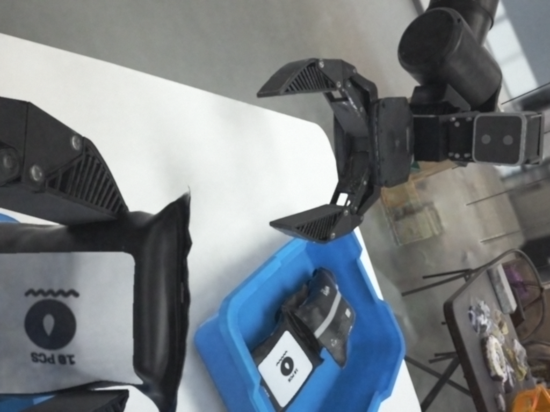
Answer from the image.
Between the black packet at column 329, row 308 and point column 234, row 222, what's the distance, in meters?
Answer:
About 0.159 m.
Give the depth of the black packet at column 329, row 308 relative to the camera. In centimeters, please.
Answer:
The black packet at column 329, row 308 sits about 53.5 cm away.
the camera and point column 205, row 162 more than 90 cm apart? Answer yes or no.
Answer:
No.
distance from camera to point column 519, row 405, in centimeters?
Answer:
Depth: 123.4 cm.
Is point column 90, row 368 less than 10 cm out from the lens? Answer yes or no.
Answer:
No.
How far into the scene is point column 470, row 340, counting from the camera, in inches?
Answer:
Around 47.9 in.
